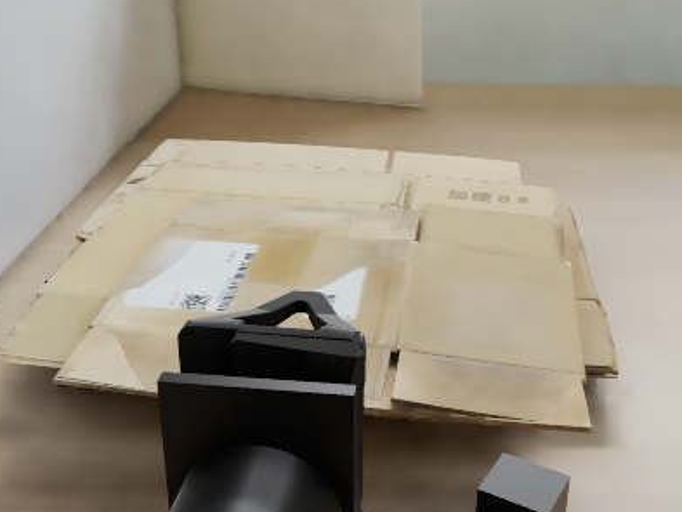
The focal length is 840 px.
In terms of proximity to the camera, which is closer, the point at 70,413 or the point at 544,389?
the point at 544,389

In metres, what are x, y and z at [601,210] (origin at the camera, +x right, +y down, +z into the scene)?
(0.245, -0.043, 0.784)

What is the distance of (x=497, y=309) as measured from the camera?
469 millimetres

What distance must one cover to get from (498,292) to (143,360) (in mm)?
200

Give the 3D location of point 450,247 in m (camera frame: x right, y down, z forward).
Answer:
(0.069, -0.006, 0.525)

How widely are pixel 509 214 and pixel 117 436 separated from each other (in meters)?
0.284

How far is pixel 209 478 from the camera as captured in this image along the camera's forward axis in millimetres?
276

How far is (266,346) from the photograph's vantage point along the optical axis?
296mm

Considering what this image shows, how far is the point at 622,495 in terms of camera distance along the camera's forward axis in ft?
1.549

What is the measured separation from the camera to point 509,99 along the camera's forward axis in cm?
106.5

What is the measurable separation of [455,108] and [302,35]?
8.28 inches

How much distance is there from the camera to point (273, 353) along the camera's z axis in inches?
11.68

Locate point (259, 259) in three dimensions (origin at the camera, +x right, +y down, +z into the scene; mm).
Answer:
(-49, 2, 516)

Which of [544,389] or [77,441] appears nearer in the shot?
[544,389]

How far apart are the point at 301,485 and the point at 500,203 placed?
1.174ft

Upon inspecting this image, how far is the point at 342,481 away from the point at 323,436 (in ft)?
0.062

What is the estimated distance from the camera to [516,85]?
3.658 feet

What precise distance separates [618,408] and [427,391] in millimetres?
197

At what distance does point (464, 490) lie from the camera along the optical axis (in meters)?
0.478

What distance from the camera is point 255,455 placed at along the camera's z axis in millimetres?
281
